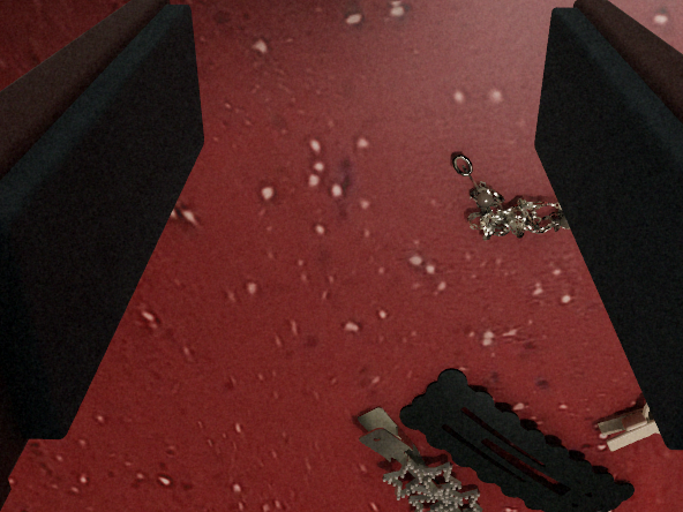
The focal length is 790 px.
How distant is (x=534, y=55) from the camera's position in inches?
7.58

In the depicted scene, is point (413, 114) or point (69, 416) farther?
point (413, 114)

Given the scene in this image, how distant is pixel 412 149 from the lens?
0.21 m

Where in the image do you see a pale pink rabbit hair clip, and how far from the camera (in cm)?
[644,422], 24.2 cm

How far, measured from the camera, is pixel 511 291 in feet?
0.75

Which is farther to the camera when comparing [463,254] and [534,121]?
[463,254]

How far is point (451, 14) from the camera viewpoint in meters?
0.19

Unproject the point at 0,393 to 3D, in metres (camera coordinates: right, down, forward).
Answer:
(-0.024, 0.010, 0.057)

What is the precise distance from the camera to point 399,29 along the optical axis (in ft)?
0.62

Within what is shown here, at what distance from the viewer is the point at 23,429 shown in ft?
0.20

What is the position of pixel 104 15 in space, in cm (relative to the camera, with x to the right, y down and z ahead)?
(-5.8, -5.8, 19.1)

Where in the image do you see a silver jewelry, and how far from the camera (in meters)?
(486, 204), 0.208 meters

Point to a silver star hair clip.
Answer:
(381, 441)

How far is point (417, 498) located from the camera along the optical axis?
0.27 metres

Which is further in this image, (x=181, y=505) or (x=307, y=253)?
(x=181, y=505)

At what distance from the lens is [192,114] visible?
0.337 feet

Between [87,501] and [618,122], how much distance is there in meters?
0.26

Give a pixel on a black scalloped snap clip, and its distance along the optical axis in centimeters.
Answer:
[423, 418], 25.1 centimeters

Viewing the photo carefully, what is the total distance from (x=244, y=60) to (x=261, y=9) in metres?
0.01

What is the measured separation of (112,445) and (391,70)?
6.22 inches

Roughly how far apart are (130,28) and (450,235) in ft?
0.47
